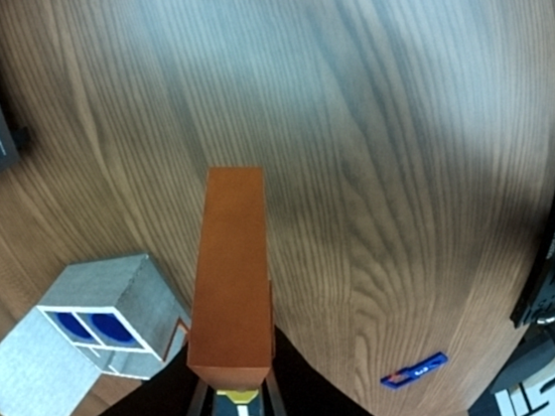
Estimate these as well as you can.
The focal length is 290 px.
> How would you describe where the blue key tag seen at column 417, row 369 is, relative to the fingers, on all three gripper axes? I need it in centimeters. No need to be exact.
22cm right, 22cm down, 12cm forward
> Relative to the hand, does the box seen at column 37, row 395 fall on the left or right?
left
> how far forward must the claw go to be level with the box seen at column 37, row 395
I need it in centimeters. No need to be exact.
4cm
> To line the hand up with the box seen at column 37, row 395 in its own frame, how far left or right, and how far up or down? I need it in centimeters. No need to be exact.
19cm left, 16cm down
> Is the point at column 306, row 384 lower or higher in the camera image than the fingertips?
lower
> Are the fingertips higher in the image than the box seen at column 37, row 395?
yes
